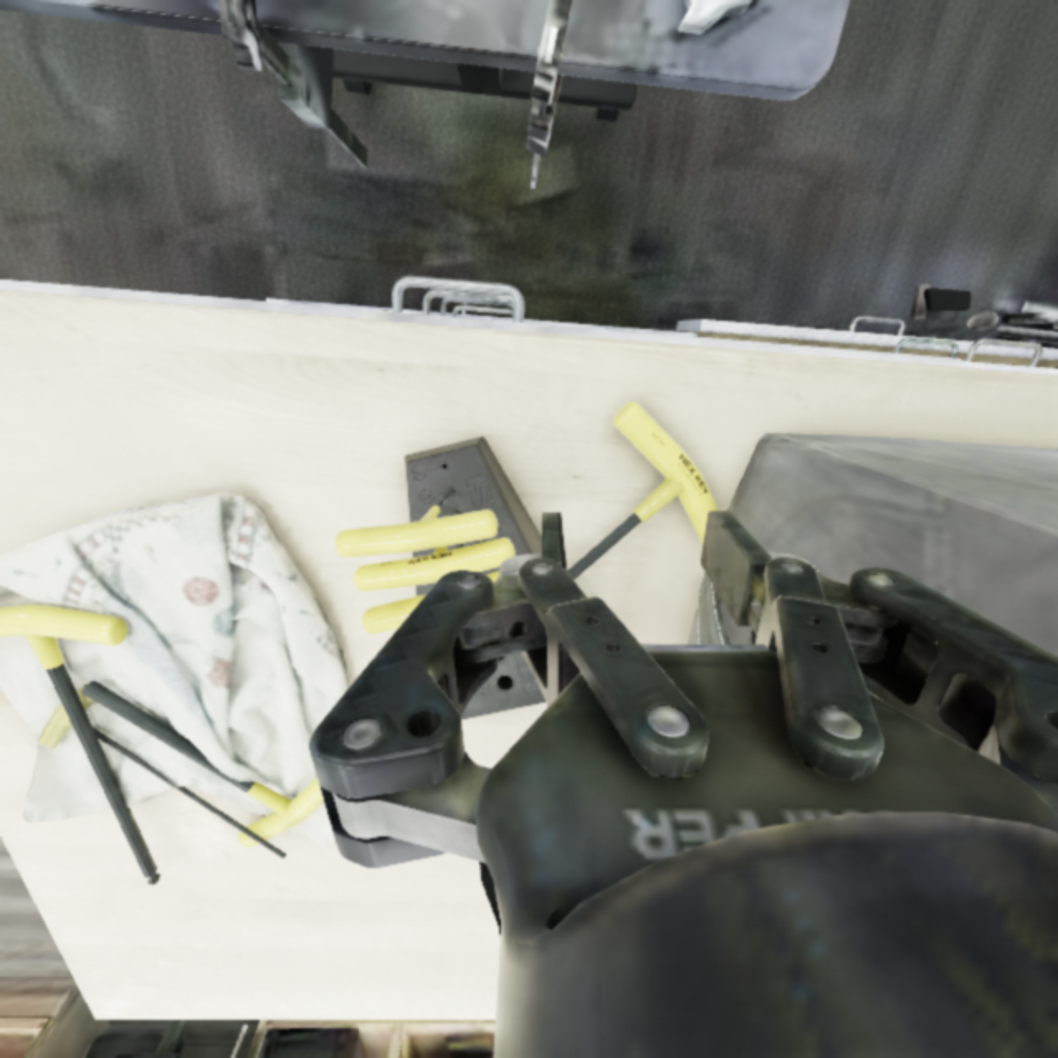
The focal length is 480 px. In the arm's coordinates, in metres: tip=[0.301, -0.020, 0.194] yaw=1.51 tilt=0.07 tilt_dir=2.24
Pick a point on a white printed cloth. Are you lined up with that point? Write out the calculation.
White printed cloth: at (223, 567)
Spot straight below the gripper: (575, 437)
Offset right in the image ≈ -0.245 m
Offset up in the image ≈ -0.083 m
Image right, in the arm's axes = (cos(yaw), sin(yaw)) = (cos(1.51), sin(1.51)) = (0.061, 0.998)
Image up, in the arm's axes = (-sin(yaw), cos(yaw)) = (-0.998, 0.061)
Move = offset right × image right + offset up × image up = -0.245 × (0.061, 0.998) + (-0.083) × (-0.998, 0.061) = (0.068, -0.250) m
New position = tip + move = (0.301, -0.020) + (0.068, -0.250) = (0.369, -0.270) m
Length of the move = √(0.068² + (-0.250)²) = 0.259 m
Lined up (within 0.02 m)? 0.259 ≥ 0.02, so no
